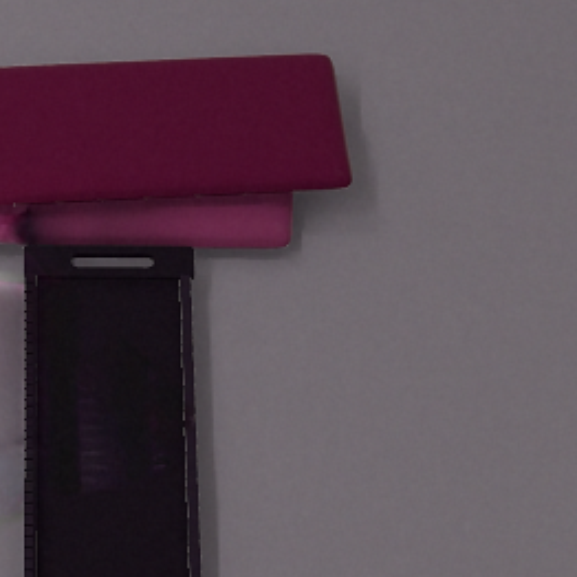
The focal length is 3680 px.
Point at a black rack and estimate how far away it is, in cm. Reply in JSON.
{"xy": [98, 450], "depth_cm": 322.3}
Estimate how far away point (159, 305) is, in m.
3.326
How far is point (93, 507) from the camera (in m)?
3.185
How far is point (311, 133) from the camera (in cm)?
342.2
